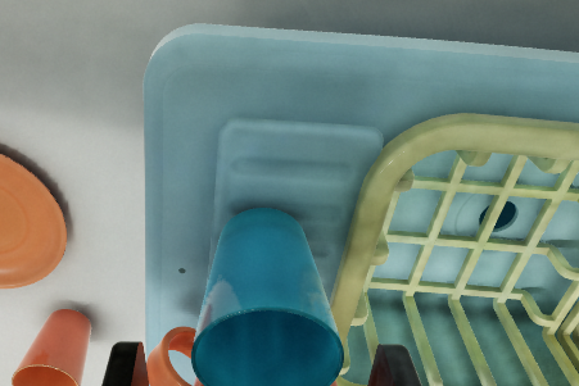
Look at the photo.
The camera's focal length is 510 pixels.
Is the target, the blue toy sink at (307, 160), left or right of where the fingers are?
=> right
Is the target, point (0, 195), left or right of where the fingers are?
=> left
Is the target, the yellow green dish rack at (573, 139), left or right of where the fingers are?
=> right
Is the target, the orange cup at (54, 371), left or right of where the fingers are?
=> left
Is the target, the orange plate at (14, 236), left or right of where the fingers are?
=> left
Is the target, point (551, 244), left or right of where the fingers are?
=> right
